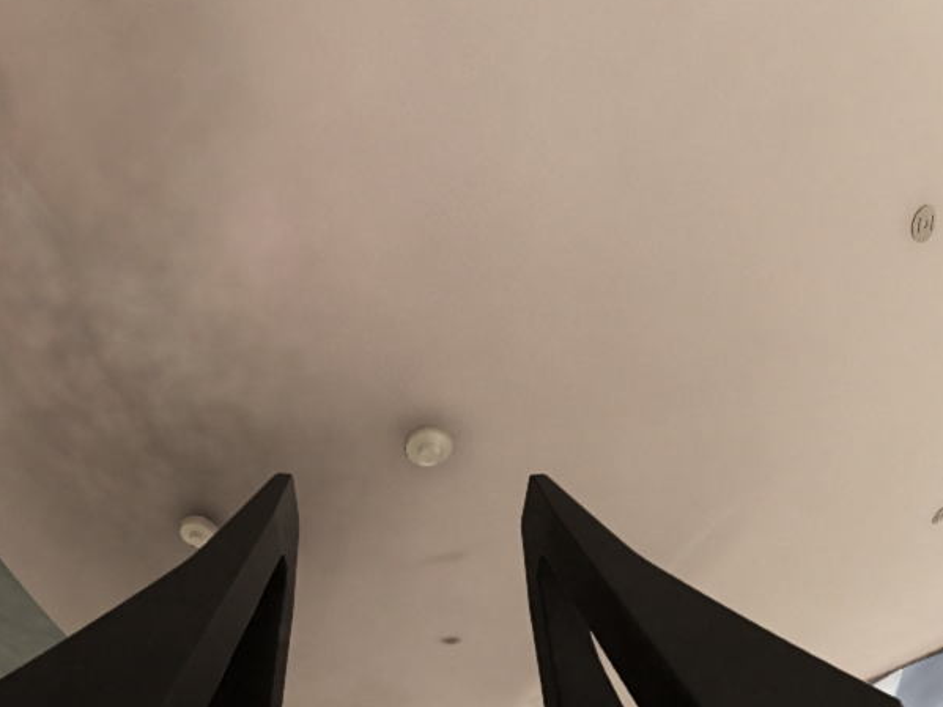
From the lens, the off-white disc near 430,438 is about 0.154 metres away.
The spot at 263,367 lies to the gripper's left.
With the gripper as reference, the spot at 178,248 sits to the left.
